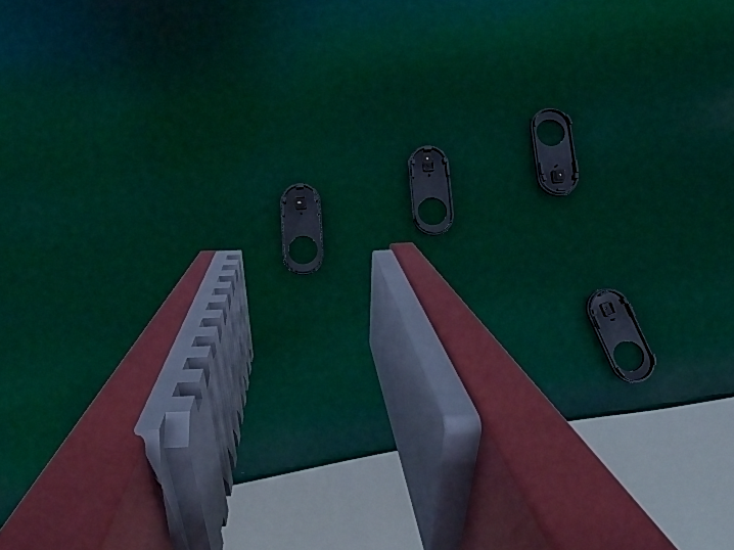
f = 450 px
Does the surface at <309, 424> appear closer to the camera than the surface at <456, 126> in this picture?
A. Yes
B. No
A. Yes
what is distance of the black shell at <310, 227> to the camera
A. 0.155 meters
B. 0.517 meters
C. 0.283 meters
A. 0.155 meters
What distance is the surface at <412, 516> from the camera at?
A. 0.088 meters
B. 0.136 meters
C. 0.056 meters
B. 0.136 meters
Tell me the distance between the camera and the surface at <707, 233>.
A. 0.080 meters
B. 0.174 meters
C. 0.037 meters
D. 0.017 meters
B. 0.174 meters
How distant is the black shell at <310, 227> from the surface at <456, 126>?
A. 0.035 meters
B. 0.122 meters
C. 0.065 meters
D. 0.227 meters
C. 0.065 meters
How far away from the viewer does the surface at <653, 483> sit?
A. 0.147 meters
B. 0.297 meters
A. 0.147 meters
